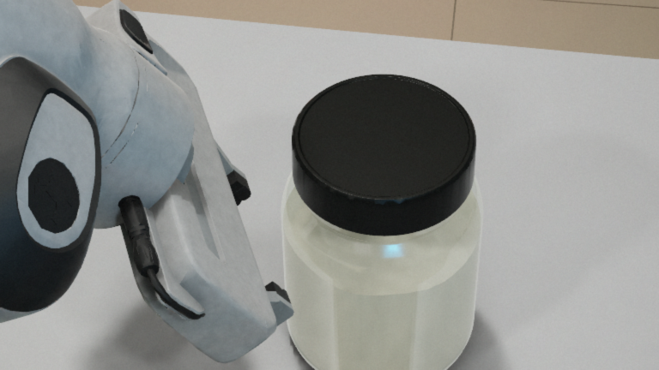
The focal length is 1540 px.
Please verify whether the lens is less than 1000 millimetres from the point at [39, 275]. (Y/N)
Y

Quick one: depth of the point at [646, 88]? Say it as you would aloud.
one thousand ninety-eight millimetres

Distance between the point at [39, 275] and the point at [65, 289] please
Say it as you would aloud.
twenty-eight millimetres

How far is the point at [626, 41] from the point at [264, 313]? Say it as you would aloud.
one thousand five hundred ninety-seven millimetres

